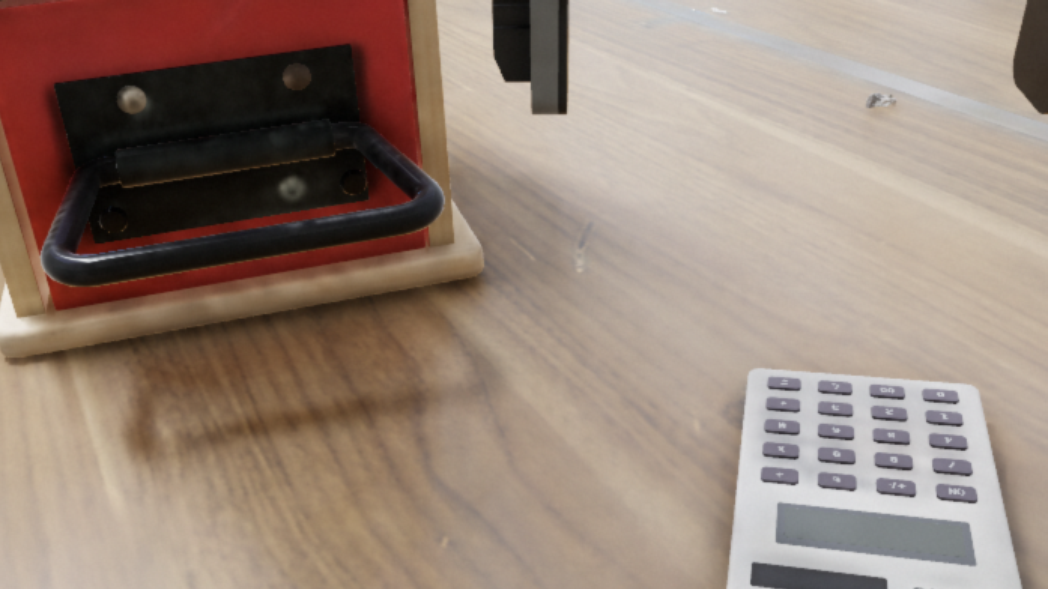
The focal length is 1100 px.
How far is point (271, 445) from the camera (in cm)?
28.1
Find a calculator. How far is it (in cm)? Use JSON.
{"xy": [823, 459], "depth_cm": 24.8}
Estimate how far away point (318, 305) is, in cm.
34.4
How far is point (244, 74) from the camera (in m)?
0.309
